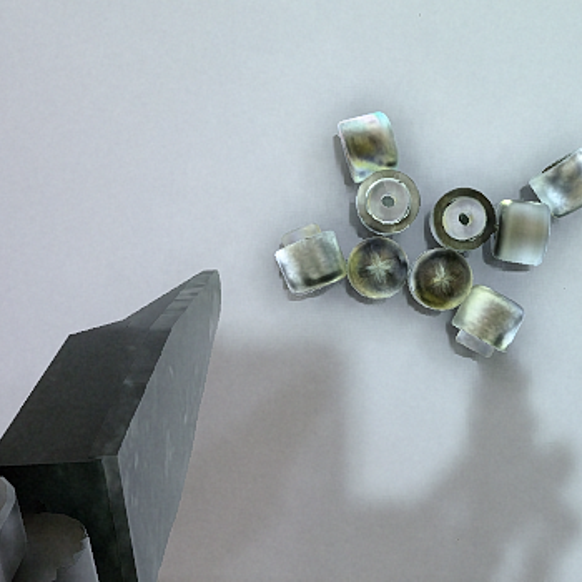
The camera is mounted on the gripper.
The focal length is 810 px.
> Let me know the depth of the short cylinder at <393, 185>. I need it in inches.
Around 7.3 in.
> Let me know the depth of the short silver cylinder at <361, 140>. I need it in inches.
Around 7.3 in.
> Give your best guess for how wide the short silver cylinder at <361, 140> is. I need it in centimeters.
Roughly 1.2 cm.
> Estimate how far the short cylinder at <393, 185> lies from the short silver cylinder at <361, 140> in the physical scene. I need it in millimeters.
13 mm or so.
